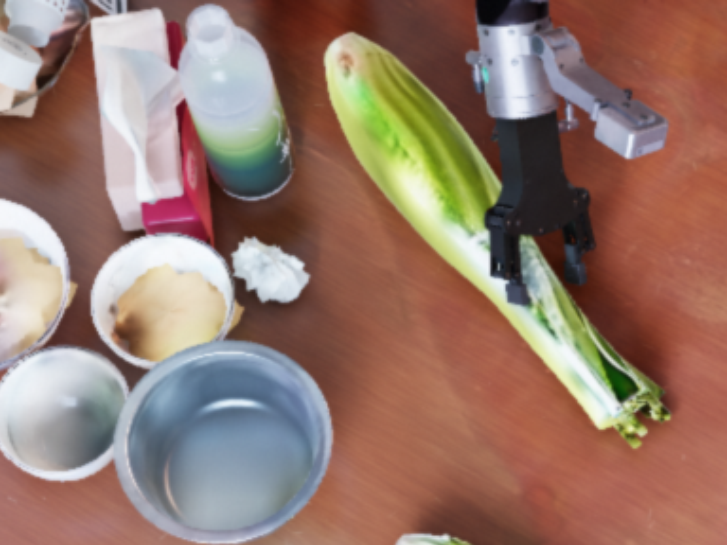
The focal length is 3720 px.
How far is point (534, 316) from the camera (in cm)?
292.7
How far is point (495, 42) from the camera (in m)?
2.864
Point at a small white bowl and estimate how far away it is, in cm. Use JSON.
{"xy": [76, 386], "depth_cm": 295.4}
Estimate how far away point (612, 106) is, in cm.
281.4
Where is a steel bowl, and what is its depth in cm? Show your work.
Pixel: (239, 464)
Edge pixels: (113, 442), (332, 442)
Span in the image = 332 - 113 = 219 px
True span ≈ 17.0 cm
Depth = focal length · true span / span in the image = 3720 · 17.0 / 219 = 288.8 cm
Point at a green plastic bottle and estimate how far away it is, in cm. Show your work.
Pixel: (245, 89)
Edge pixels: (196, 129), (280, 101)
Span in the image = √((280 - 196)² + (129 - 101)²) = 89 px
True span ≈ 6.9 cm
Depth = focal length · true span / span in the image = 3720 · 6.9 / 89 = 288.4 cm
